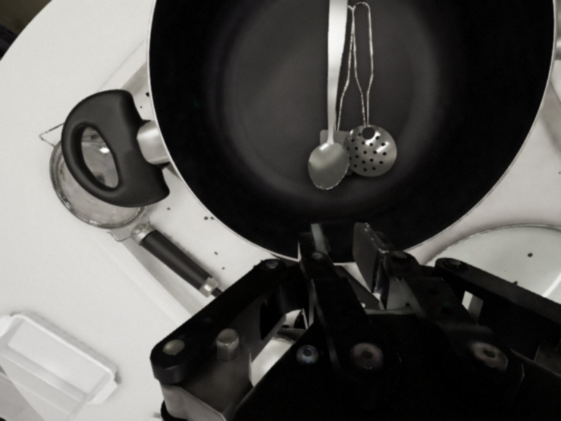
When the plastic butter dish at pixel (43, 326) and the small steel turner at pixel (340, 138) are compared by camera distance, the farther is the plastic butter dish.
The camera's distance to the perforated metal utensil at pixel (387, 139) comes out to 11 inches.
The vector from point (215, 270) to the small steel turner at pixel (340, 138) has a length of 8 inches.
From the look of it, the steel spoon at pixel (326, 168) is 11 inches from the camera.
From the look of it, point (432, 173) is 10 inches from the camera.
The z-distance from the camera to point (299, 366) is 3 inches.
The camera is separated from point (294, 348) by 3 inches.
